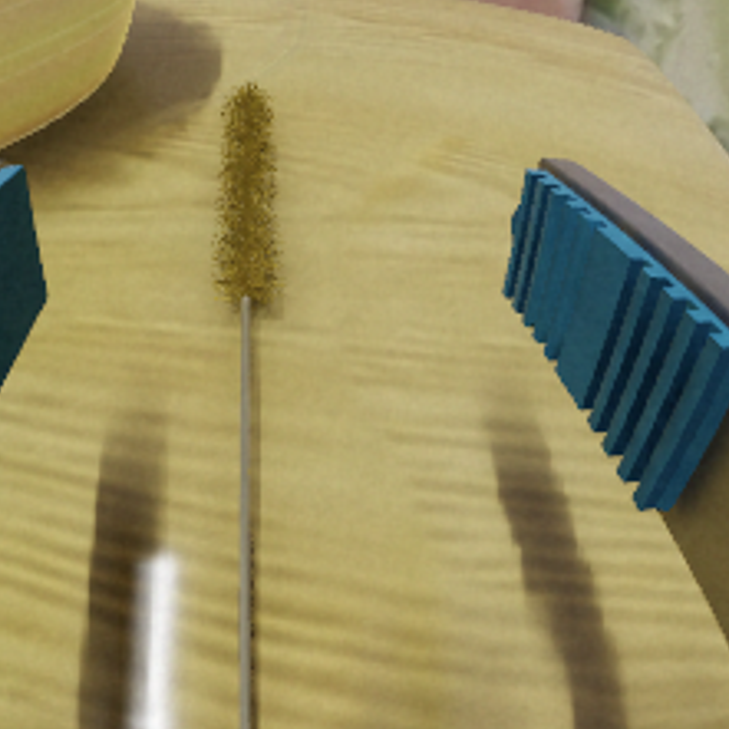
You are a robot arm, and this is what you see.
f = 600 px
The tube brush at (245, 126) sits 182 millimeters from the camera.
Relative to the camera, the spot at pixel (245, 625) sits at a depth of 89 millimeters.
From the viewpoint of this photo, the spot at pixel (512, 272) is 87 millimeters away.
